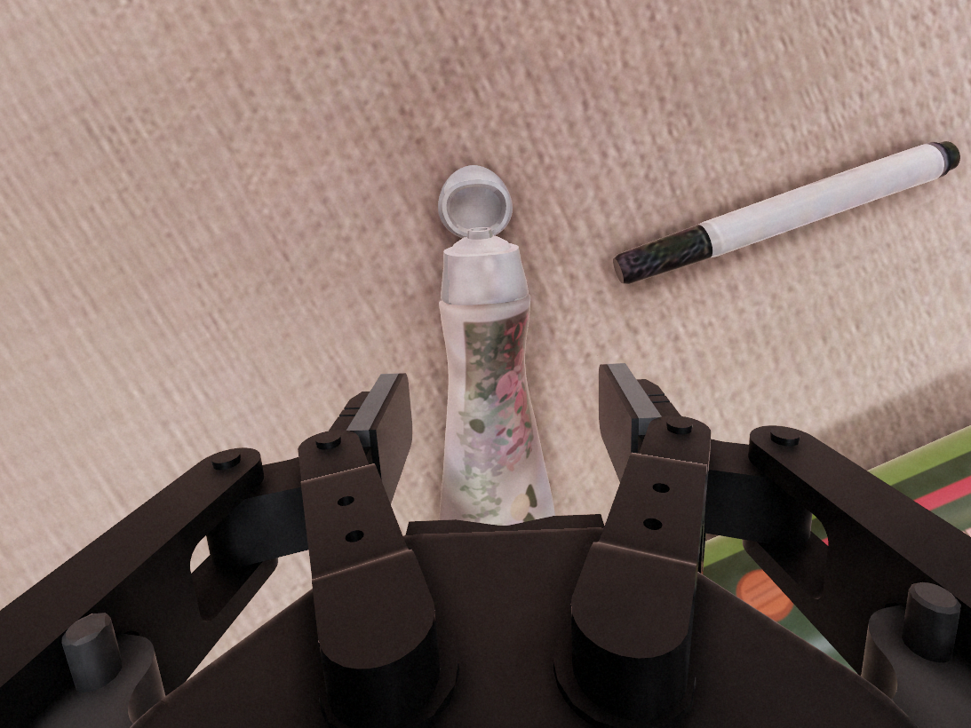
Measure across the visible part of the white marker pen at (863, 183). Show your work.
Actual size ≈ 10.7 cm
Endpoints: (710, 238), (959, 150)
Size in pixels = √((959 − 710)² + (238 − 150)²) = 264 px
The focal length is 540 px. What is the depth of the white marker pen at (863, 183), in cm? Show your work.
Depth = focal length × actual size ÷ size in pixels = 540 × 10.7 ÷ 264 = 21.9 cm
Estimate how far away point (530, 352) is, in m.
0.237
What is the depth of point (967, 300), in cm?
24.3
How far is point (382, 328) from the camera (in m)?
0.232
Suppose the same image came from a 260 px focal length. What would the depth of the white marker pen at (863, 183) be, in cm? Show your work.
Depth = focal length × actual size ÷ size in pixels = 260 × 10.7 ÷ 264 = 10.5 cm
